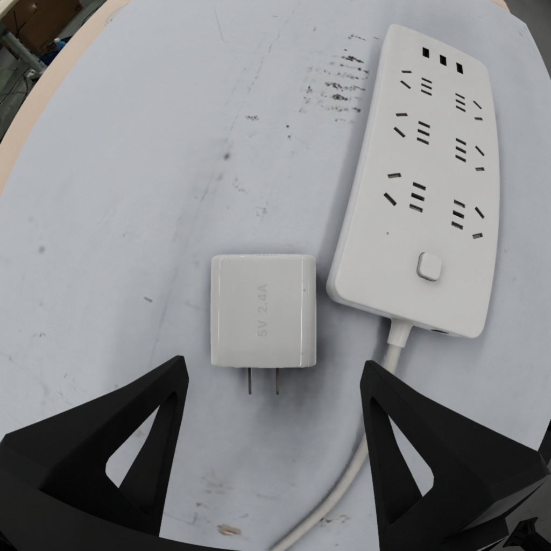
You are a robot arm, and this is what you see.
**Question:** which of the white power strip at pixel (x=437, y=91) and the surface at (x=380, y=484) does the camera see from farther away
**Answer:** the white power strip at pixel (x=437, y=91)

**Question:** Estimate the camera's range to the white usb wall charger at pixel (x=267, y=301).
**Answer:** 120 millimetres

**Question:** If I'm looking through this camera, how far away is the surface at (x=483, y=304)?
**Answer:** 119 millimetres

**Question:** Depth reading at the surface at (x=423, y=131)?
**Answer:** 131 millimetres

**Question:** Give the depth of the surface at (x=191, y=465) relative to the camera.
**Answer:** 139 millimetres

